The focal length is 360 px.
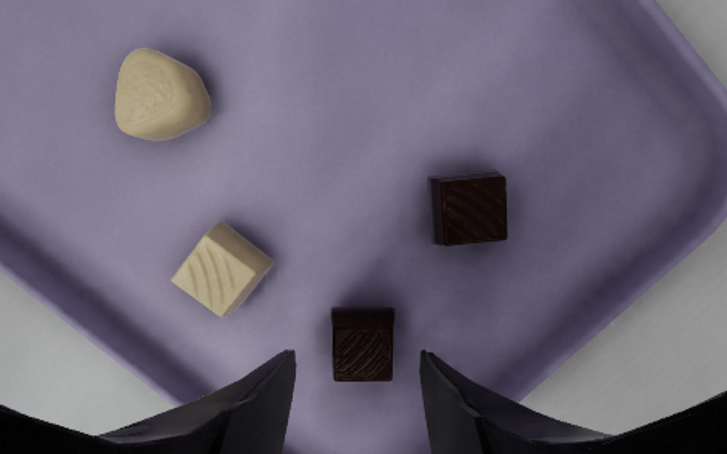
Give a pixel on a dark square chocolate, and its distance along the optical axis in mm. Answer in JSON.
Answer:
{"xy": [371, 342], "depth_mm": 132}

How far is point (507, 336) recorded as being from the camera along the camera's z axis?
149 mm

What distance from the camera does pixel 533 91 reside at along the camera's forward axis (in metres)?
0.135

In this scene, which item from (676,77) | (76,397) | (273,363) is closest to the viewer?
(273,363)

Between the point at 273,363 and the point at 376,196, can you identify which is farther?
the point at 376,196

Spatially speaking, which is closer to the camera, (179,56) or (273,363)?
(273,363)

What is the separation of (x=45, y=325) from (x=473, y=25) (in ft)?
0.684

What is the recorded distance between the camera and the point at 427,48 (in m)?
0.133

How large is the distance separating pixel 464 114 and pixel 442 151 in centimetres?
1.5

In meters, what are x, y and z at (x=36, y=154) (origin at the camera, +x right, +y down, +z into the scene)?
(-0.124, -0.027, 0.138)

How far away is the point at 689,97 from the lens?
0.431ft

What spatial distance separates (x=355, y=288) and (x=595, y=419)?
0.125m

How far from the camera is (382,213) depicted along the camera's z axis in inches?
5.57

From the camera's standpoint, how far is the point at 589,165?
13.9 centimetres

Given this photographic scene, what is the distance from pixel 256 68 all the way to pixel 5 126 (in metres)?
0.097

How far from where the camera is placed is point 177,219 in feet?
0.465

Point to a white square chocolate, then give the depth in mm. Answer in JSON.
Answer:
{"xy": [227, 271], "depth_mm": 128}

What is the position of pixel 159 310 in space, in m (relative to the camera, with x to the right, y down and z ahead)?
(-0.084, 0.035, 0.147)

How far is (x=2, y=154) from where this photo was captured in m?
0.138
